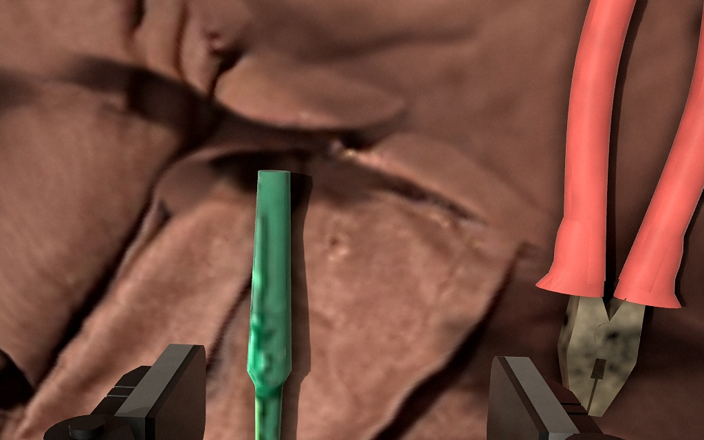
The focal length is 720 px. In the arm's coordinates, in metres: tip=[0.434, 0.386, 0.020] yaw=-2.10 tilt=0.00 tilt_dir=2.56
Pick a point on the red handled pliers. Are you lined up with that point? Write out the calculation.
Red handled pliers: at (571, 269)
Spot straight below the gripper: (350, 268)
Gap right in the image ≈ 0.077 m
Gap up in the image ≈ 0.005 m
Image right, in the arm's axes = (cos(yaw), sin(yaw)) = (cos(-2.10), sin(-2.10)) = (-0.505, -0.863)
Image up, in the arm's axes = (-sin(yaw), cos(yaw)) = (0.863, -0.505)
Move = gap right × image right + gap up × image up = 0.077 × (-0.505, -0.863) + 0.005 × (0.863, -0.505) = (-0.035, -0.069) m
Target = tip + move = (0.434, 0.386) + (-0.035, -0.069) = (0.399, 0.317) m
Distance to move = √((-0.035)² + (-0.069)²) = 0.077 m
Lined up (within 0.02 m)? 0.077 ≥ 0.02, so no
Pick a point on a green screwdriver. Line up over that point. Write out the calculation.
Green screwdriver: at (272, 207)
Spot straight below the gripper: (350, 268)
Gap right in the image ≈ -0.028 m
Gap up in the image ≈ 0.023 m
Image right, in the arm's axes = (cos(yaw), sin(yaw)) = (cos(-2.10), sin(-2.10)) = (-0.505, -0.863)
Image up, in the arm's axes = (-sin(yaw), cos(yaw)) = (0.863, -0.505)
Move = gap right × image right + gap up × image up = -0.028 × (-0.505, -0.863) + 0.023 × (0.863, -0.505) = (0.034, 0.013) m
Target = tip + move = (0.434, 0.386) + (0.034, 0.013) = (0.468, 0.399) m
Distance to move = √(0.034² + 0.013²) = 0.036 m
Already lined up (within 0.02 m)? 0.036 ≥ 0.02, so no
